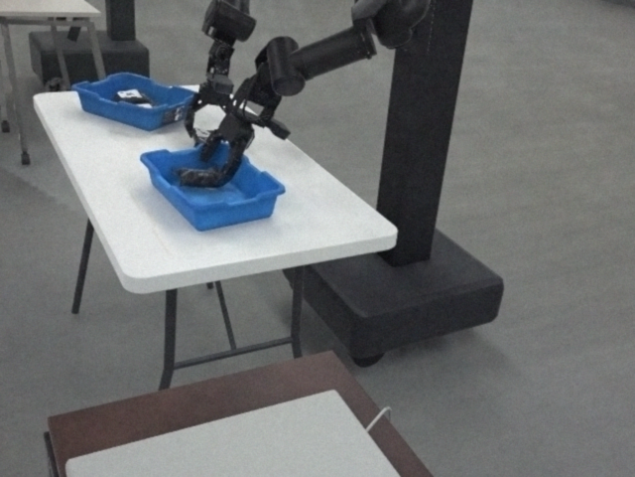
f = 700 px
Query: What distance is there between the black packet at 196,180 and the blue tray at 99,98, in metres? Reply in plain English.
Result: Best guess: 0.6 m.
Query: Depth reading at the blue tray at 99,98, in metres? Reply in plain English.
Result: That's 2.1 m.
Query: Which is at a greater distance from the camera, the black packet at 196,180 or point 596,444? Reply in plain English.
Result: That's point 596,444.
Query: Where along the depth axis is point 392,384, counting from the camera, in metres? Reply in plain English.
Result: The camera is 2.3 m from point 392,384.
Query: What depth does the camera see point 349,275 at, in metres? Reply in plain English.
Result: I'd estimate 2.3 m.
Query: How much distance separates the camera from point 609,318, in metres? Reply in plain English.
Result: It's 2.8 m away.
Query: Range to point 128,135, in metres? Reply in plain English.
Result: 2.0 m from the camera.
